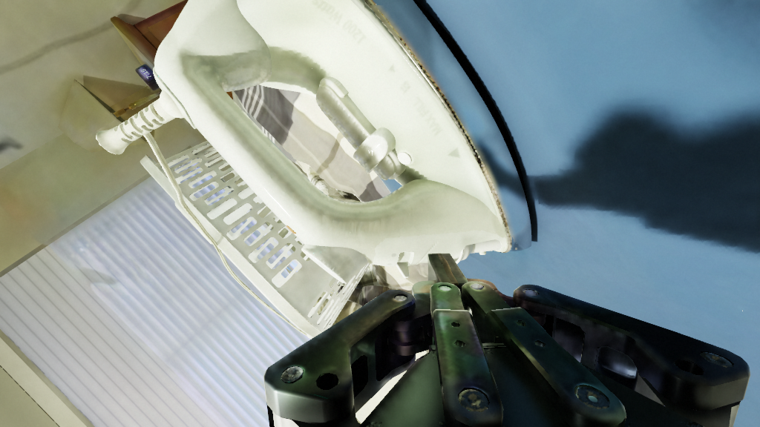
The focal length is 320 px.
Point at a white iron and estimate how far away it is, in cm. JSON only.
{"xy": [447, 155], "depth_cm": 18.0}
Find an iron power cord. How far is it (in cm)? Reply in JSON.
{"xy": [164, 107], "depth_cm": 17.0}
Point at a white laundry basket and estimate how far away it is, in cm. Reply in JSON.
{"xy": [272, 284], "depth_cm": 59.2}
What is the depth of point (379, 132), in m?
0.185
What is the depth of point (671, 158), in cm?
13.1
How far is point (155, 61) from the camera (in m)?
0.160
